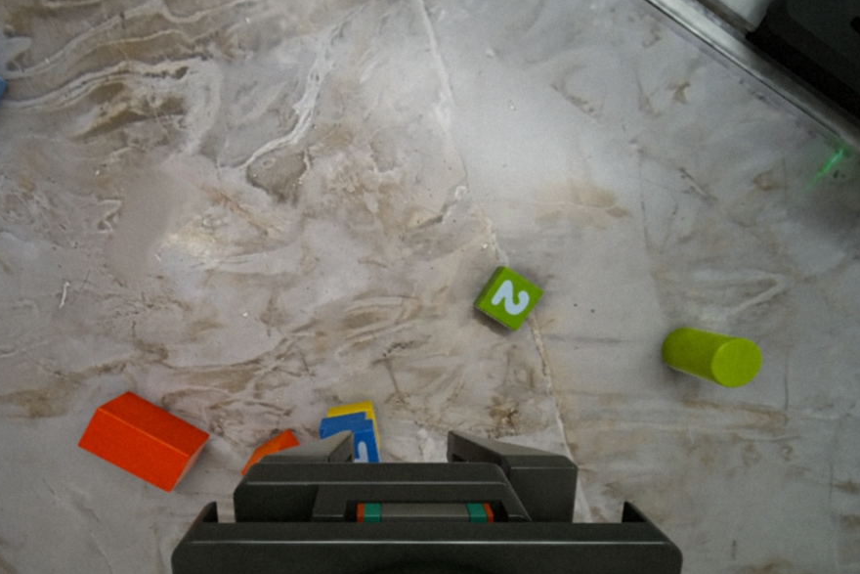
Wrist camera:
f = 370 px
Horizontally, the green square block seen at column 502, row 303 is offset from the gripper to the right.
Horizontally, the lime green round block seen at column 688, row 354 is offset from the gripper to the right.
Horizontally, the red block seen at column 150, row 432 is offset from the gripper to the left.
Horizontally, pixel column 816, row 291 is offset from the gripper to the right.
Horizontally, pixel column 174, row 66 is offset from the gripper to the left.
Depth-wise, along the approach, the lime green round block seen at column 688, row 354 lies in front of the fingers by 2 inches.
